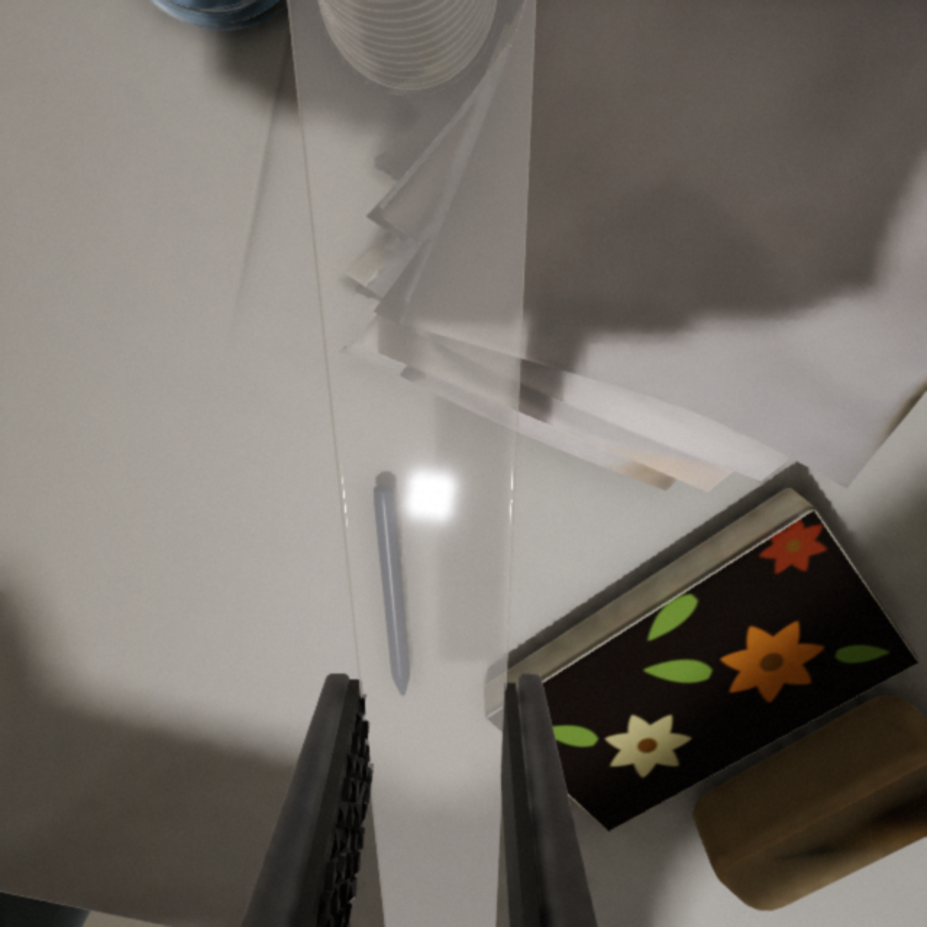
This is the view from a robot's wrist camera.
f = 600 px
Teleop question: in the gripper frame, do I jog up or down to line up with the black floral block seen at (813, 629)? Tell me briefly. Shift down.
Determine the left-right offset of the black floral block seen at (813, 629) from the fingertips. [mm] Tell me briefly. Just about 139 mm right.
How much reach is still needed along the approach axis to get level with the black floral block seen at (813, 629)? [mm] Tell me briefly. 101 mm.
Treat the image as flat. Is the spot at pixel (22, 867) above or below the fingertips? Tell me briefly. The spot at pixel (22, 867) appears below the fingertips in the image.
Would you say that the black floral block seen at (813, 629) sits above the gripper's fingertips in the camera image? Yes.
